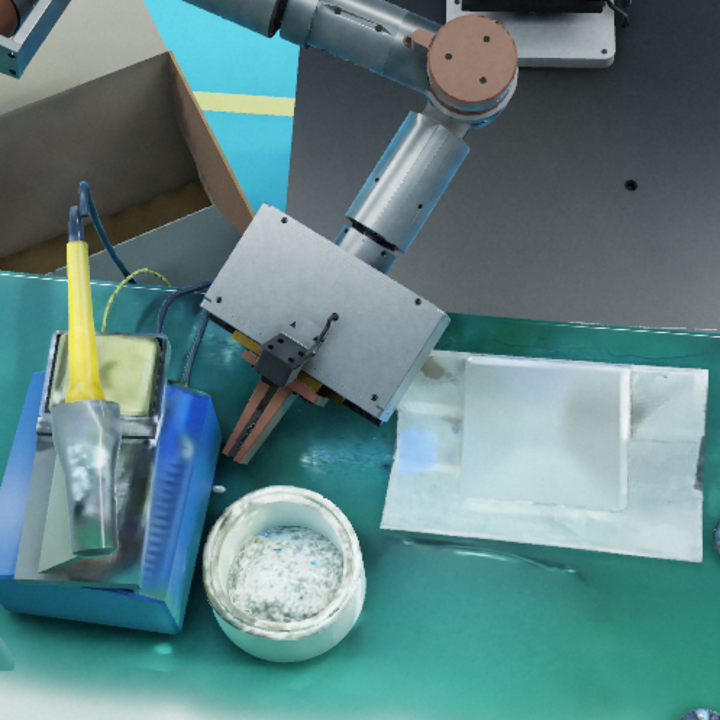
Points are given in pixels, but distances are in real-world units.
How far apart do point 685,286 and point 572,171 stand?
6.33 inches

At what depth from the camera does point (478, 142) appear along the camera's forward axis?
1.49 meters

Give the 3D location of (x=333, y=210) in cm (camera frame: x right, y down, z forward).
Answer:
(-2.5, -14.4, 145.7)

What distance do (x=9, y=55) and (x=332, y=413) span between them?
12.90 inches

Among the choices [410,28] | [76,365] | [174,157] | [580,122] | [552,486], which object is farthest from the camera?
[174,157]

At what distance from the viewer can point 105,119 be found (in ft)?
5.70

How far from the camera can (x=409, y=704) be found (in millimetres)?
972

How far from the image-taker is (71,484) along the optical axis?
0.88m

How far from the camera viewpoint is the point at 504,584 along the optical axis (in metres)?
1.00

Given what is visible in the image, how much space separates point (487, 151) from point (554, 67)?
4.80 inches

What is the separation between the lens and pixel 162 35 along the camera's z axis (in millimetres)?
2028

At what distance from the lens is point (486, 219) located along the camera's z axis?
1446 mm

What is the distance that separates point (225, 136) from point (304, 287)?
0.99 metres

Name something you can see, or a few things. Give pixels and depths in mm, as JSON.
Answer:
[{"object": "round open container", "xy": [277, 535], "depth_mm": 1018}, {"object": "white rectangular sheet", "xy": [619, 481], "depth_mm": 1029}, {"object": "yellow soldering iron", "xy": [84, 374], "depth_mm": 902}]

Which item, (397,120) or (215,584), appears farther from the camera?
(397,120)

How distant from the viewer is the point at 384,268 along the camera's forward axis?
1.01 metres

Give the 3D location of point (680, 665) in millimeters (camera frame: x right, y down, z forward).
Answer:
(205, 196, 975)
